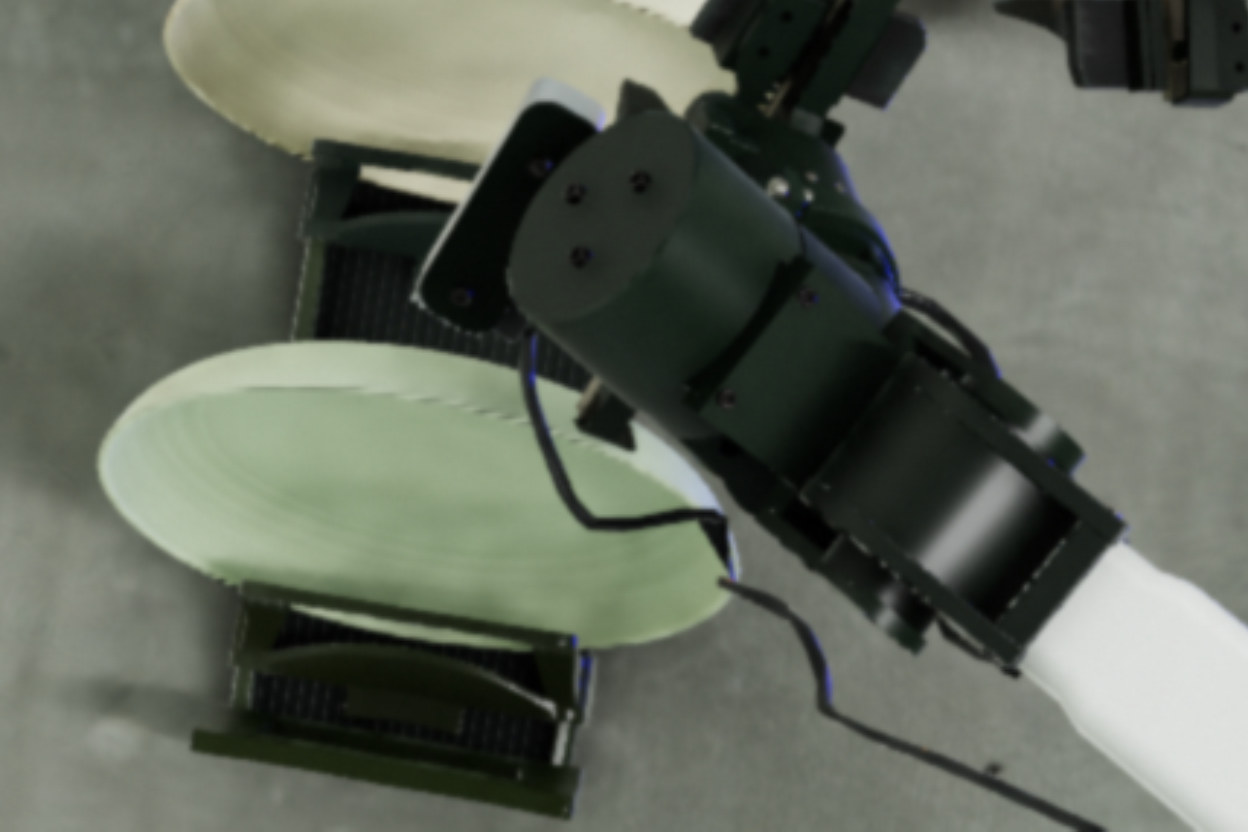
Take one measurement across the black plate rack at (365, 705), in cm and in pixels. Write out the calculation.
Physical span ≈ 11.2 cm
Edges: (230, 665), (578, 728)
Span in pixels = √((578 - 230)² + (728 - 665)²) = 354 px
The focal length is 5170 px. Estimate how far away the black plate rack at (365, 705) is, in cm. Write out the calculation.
Depth = focal length × physical span / span in pixels = 5170 × 11.2 / 354 = 163.6 cm
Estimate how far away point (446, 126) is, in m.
1.658
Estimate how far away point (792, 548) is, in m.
1.264
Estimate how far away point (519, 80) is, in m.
1.622
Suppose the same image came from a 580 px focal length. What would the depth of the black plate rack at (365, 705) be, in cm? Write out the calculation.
Depth = focal length × physical span / span in pixels = 580 × 11.2 / 354 = 18.4 cm
